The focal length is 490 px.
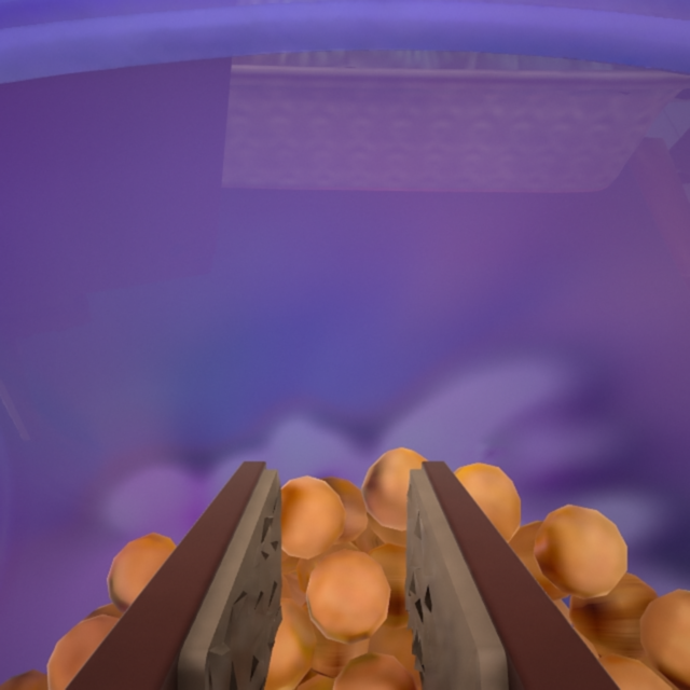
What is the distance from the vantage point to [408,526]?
72 millimetres

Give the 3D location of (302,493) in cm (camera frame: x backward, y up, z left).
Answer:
(-10.7, -3.2, 0.9)

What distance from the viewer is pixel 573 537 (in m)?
0.094

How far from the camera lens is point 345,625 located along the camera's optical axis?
0.094 m

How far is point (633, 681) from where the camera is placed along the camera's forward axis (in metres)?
0.085

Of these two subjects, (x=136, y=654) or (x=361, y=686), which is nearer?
(x=136, y=654)

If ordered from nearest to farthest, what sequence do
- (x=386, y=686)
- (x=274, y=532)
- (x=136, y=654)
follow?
(x=136, y=654), (x=274, y=532), (x=386, y=686)

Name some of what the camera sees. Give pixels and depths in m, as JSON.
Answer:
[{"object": "orange ball", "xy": [356, 583], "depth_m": 0.096}]

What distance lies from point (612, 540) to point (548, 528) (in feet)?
0.037

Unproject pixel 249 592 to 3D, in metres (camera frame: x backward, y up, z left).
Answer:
(-0.049, -0.025, 0.009)

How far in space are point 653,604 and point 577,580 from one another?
1.7 centimetres

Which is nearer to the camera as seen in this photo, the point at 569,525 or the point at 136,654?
the point at 136,654

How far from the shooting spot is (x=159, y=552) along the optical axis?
0.106m

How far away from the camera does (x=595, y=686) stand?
0.032 m

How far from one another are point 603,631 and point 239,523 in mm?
87

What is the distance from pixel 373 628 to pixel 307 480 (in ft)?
0.104

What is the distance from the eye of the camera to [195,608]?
4.0 cm

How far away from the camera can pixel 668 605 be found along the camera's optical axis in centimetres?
9.1
